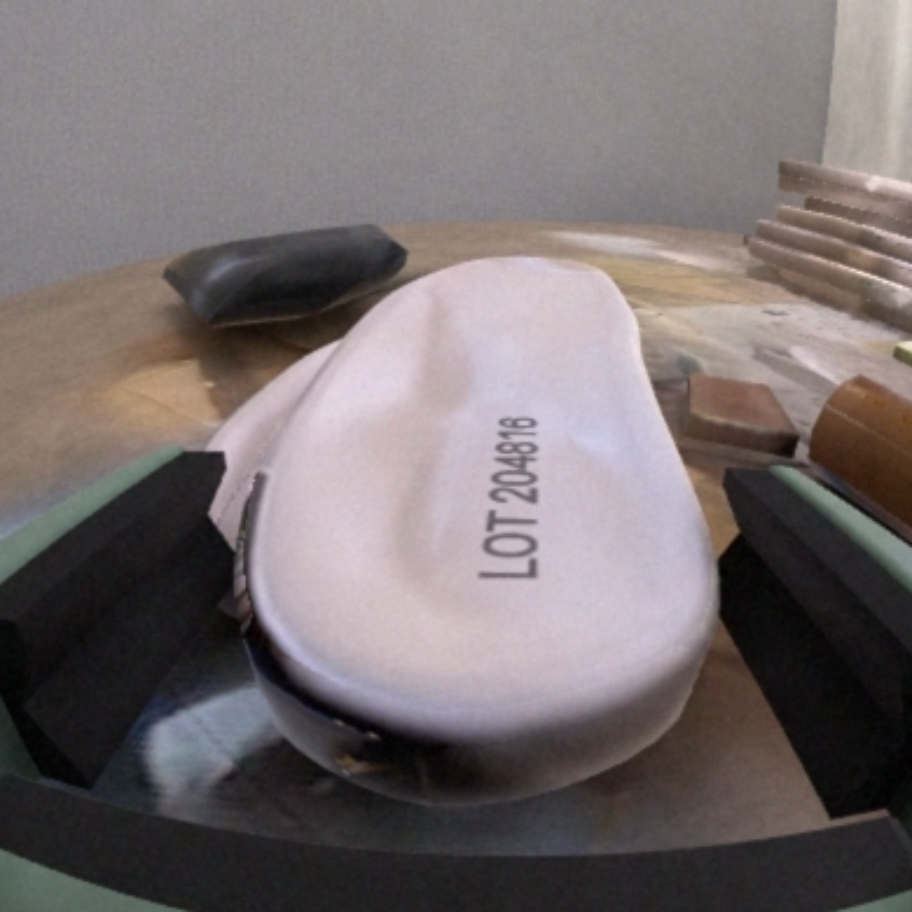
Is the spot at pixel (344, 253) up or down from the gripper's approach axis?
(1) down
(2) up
2
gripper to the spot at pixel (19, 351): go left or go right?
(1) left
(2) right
1
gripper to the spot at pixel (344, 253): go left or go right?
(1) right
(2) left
2
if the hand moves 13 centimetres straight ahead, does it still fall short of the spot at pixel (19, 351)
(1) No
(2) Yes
2
